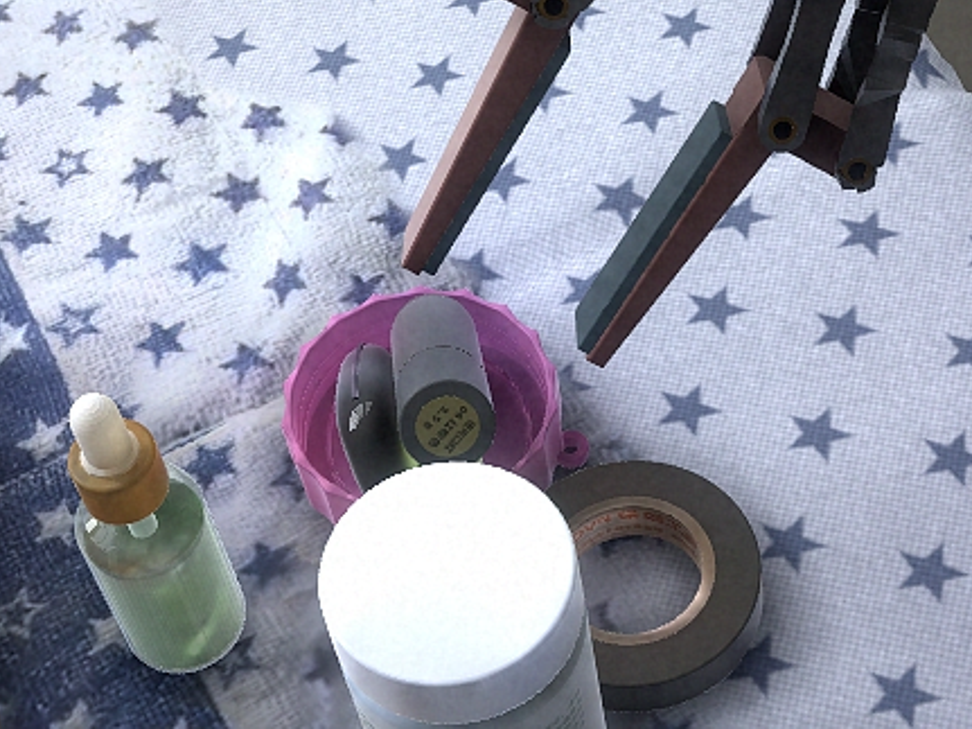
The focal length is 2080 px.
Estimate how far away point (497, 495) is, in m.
0.398
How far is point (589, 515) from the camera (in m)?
0.495
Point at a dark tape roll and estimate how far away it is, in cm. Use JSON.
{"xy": [643, 669], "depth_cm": 46.9}
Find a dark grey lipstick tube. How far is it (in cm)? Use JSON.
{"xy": [438, 389], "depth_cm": 46.3}
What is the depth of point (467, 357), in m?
0.484
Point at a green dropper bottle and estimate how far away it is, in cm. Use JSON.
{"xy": [170, 554], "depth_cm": 46.0}
